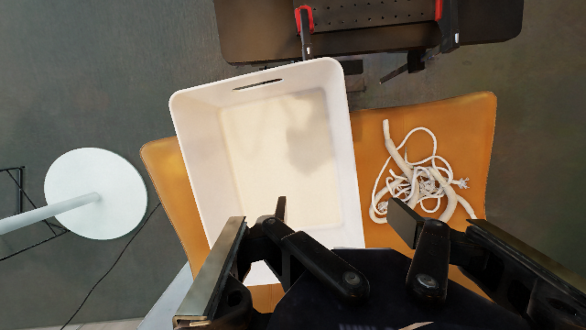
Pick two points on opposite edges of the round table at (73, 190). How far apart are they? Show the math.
Real size ≈ 53.0 cm
Edge pixels: (72, 231), (76, 149)
Apparent size = √((76 − 72)² + (231 − 149)²) = 82 px
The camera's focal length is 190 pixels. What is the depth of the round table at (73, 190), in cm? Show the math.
Depth = focal length × real size ÷ apparent size = 190 × 53.0 ÷ 82 = 122.8 cm
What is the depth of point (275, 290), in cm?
48.5
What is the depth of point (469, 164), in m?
0.508
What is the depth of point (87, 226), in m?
1.187
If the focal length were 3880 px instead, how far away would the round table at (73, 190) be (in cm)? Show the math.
Depth = focal length × real size ÷ apparent size = 3880 × 53.0 ÷ 82 = 2507.8 cm
